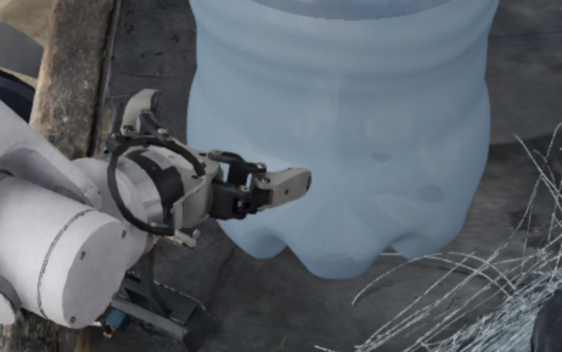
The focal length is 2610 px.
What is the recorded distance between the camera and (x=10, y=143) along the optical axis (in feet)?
5.436

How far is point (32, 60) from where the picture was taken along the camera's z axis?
257.3cm

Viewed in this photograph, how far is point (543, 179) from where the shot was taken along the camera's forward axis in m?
2.127

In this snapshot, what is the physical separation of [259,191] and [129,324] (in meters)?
0.141

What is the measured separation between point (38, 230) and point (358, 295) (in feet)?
1.476

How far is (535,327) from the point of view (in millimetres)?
1784

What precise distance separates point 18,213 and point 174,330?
0.204m

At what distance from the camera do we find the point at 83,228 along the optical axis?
1.645 meters

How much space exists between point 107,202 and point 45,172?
2.09 inches

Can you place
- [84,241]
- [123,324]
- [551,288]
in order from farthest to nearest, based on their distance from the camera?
1. [551,288]
2. [123,324]
3. [84,241]

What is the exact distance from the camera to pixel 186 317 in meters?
1.815

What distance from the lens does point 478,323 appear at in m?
1.956

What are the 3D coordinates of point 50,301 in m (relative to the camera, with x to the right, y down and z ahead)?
(-0.146, 0.079, 1.645)

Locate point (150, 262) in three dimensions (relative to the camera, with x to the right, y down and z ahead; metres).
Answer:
(-0.089, 0.059, 1.765)

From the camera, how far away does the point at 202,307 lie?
71.82 inches

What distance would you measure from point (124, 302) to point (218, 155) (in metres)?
0.127

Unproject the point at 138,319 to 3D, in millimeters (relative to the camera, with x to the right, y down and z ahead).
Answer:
(-101, 101, 1835)

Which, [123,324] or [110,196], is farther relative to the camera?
[123,324]

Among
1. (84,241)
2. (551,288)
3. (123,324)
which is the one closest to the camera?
(84,241)

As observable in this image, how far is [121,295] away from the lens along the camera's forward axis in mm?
1836

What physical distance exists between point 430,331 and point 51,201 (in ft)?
1.370

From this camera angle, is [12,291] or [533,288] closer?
[12,291]
